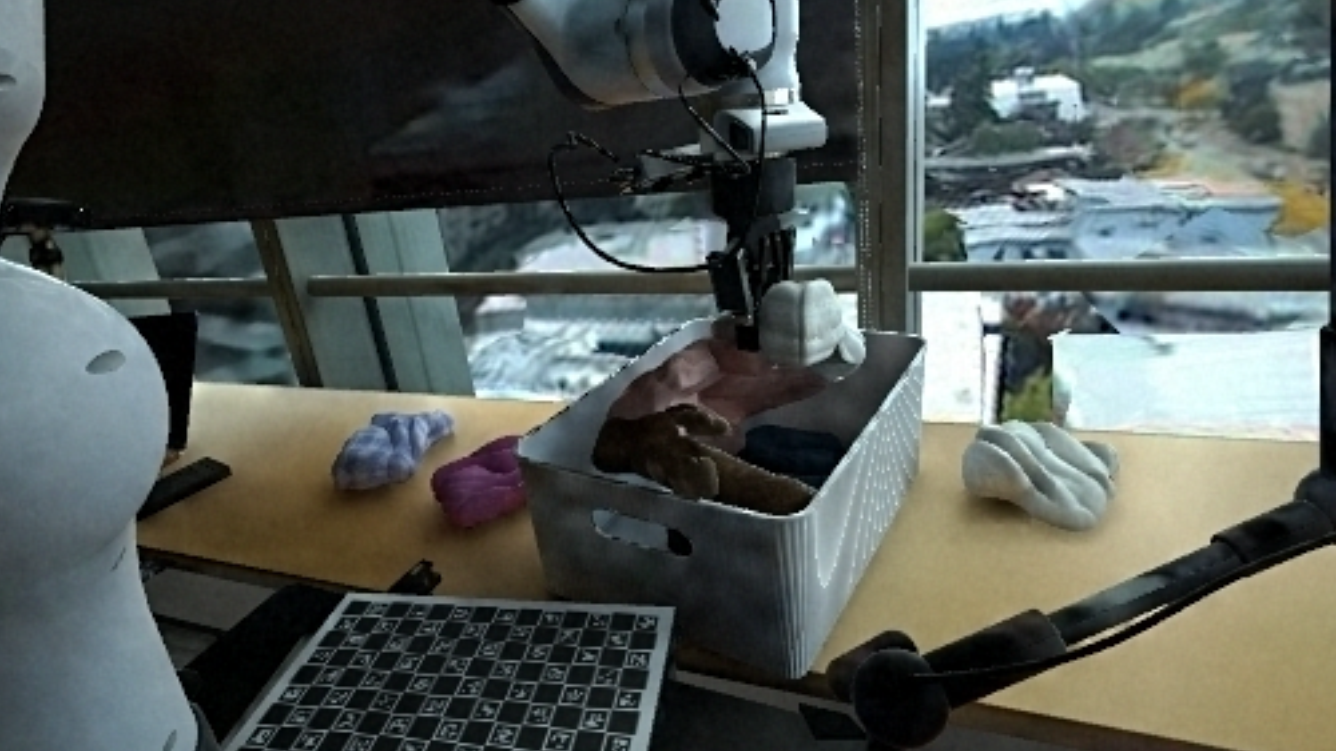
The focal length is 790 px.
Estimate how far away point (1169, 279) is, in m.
0.89
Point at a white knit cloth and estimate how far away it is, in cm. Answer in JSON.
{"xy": [816, 316], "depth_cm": 70.7}
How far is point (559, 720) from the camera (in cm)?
54.6
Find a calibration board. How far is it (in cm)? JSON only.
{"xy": [431, 688], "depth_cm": 59.1}
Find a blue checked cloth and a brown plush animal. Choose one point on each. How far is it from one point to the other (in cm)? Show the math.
Blue checked cloth: at (396, 442), depth ≈ 106.4 cm
Brown plush animal: at (618, 447), depth ≈ 65.3 cm
Difference in the image plane ≈ 28.8 cm
Depth difference = 106.4 − 65.3 = 41.1 cm
Total distance = √(difference in the image plane² + depth difference²) = √(28.8² + 41.1²) = 50.2 cm
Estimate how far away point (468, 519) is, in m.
0.91
